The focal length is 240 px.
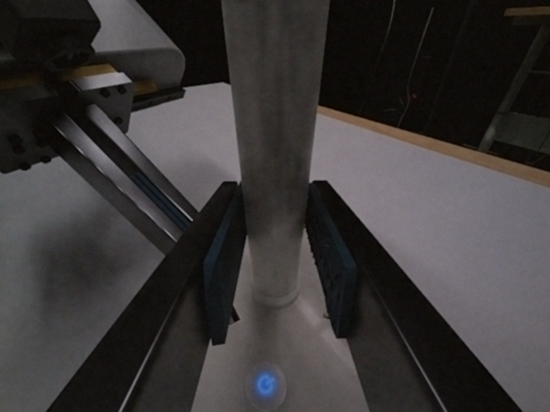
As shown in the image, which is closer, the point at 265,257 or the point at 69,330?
the point at 265,257

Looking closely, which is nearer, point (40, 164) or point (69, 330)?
point (69, 330)

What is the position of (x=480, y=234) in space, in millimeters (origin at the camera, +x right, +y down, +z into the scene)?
(155, 22, 181)

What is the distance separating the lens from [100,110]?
110mm

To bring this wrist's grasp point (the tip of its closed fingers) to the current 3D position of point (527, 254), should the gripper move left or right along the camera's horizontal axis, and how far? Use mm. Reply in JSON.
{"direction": "right", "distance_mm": 173}

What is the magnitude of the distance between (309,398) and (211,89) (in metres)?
0.68

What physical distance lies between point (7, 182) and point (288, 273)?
1.101ft

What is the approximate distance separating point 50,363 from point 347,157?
0.968 ft

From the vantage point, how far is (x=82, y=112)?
106mm

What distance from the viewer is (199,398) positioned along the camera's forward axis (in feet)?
0.26

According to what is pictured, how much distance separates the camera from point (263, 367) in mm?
84

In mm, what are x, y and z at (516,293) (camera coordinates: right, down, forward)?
(143, 51, 142)

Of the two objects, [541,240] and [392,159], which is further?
[392,159]

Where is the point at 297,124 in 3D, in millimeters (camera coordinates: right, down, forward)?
(6, -20, 58)

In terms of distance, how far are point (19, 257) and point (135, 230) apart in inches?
2.95

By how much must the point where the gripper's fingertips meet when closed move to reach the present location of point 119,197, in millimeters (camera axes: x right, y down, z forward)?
(-67, -3, 9)

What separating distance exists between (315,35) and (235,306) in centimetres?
10.0

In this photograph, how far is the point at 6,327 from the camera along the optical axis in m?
0.13

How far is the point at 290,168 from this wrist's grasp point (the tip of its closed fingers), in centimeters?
3.1

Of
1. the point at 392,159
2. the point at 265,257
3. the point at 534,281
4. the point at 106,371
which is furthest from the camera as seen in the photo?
the point at 392,159

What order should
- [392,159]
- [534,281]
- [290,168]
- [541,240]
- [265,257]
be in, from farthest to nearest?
1. [392,159]
2. [541,240]
3. [534,281]
4. [265,257]
5. [290,168]

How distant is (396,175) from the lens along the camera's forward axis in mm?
254

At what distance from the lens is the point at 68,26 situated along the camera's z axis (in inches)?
3.07

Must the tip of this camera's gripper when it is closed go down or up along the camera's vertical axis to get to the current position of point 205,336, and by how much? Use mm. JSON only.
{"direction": "down", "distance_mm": 25}

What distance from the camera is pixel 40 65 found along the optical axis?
0.10m

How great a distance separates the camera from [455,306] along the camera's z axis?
135 mm

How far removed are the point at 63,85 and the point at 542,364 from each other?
0.25 m
